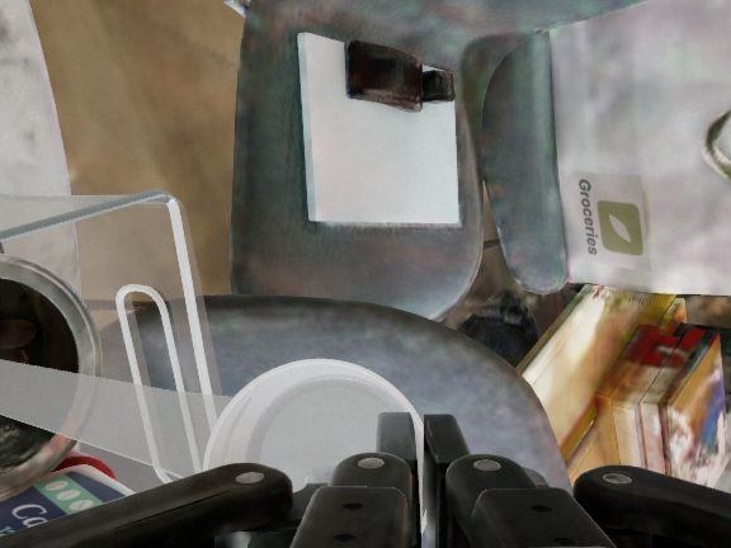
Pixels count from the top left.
range to the point at (243, 65): 31.9 inches
the books near (630, 359)-the black rectangular block near (380, 70) closer to camera: the black rectangular block
farther from viewpoint the book near (706, 447) vs the white slab near (383, 178): the book
